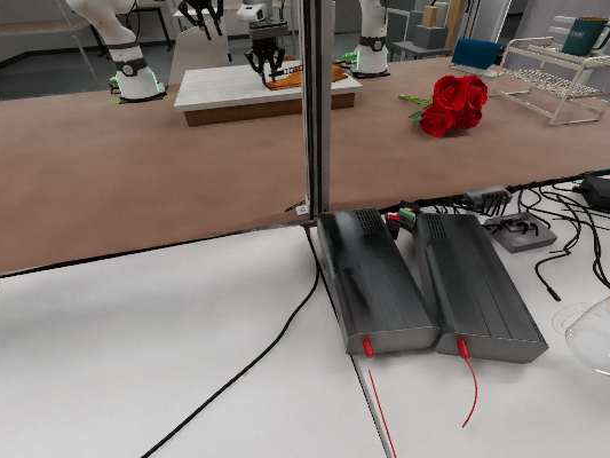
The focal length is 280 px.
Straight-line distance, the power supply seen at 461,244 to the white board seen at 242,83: 98.4 cm.
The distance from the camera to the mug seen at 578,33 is 83.2 cm.
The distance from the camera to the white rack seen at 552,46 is 99.6 cm.
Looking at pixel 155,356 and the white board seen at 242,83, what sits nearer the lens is pixel 155,356.
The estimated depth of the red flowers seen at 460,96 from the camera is 77.8 cm.
